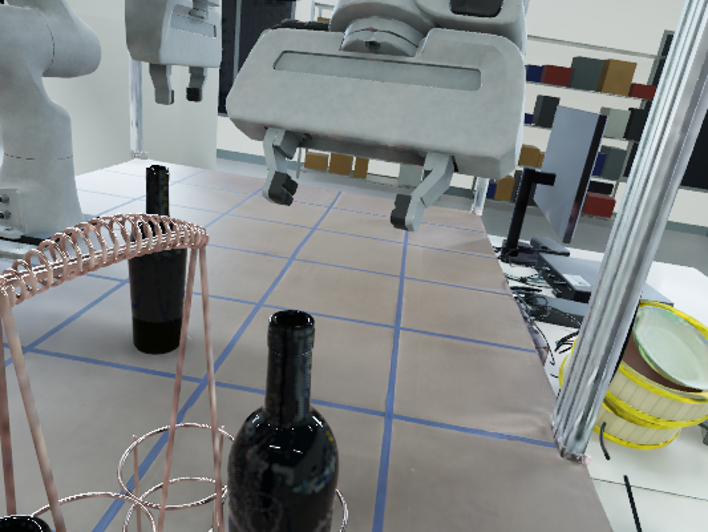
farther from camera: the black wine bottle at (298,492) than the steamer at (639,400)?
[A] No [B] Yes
A
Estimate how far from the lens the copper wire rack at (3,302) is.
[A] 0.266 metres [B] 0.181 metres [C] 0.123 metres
B
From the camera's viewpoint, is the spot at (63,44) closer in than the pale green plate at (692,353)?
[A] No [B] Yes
A
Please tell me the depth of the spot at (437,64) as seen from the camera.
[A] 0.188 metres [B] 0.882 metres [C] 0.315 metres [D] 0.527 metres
C
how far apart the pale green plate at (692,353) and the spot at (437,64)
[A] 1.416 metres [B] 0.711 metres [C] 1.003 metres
B
